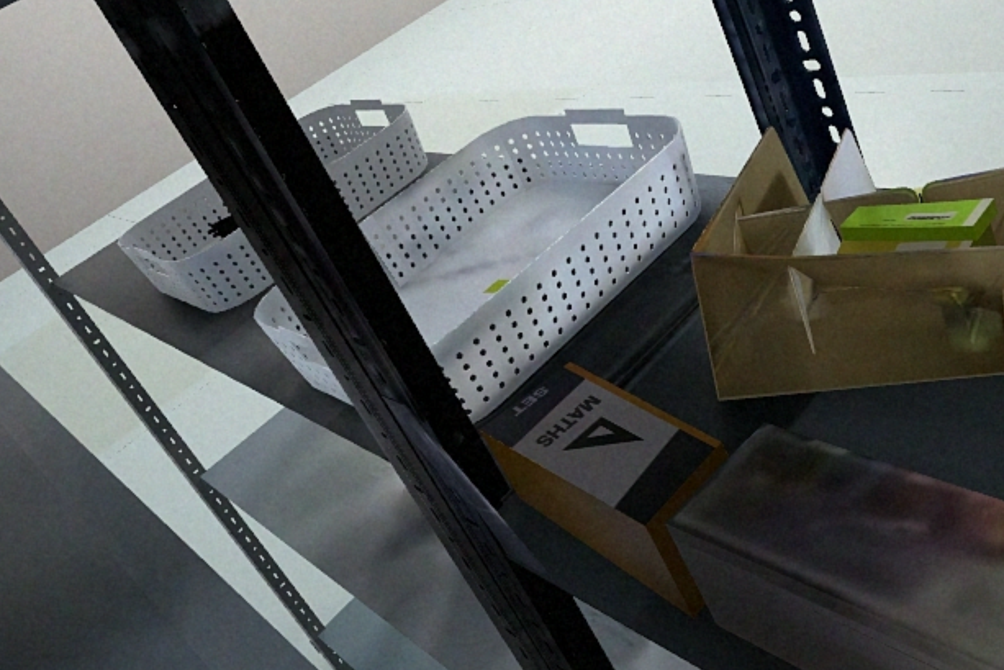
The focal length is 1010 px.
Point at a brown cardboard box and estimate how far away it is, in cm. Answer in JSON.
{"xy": [782, 325], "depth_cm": 56.9}
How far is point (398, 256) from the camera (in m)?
0.926
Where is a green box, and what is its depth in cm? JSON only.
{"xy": [922, 215], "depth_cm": 55.6}
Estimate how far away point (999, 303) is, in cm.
50.3
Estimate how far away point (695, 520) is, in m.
0.431
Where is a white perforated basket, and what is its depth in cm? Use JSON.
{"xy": [528, 272], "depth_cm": 69.4}
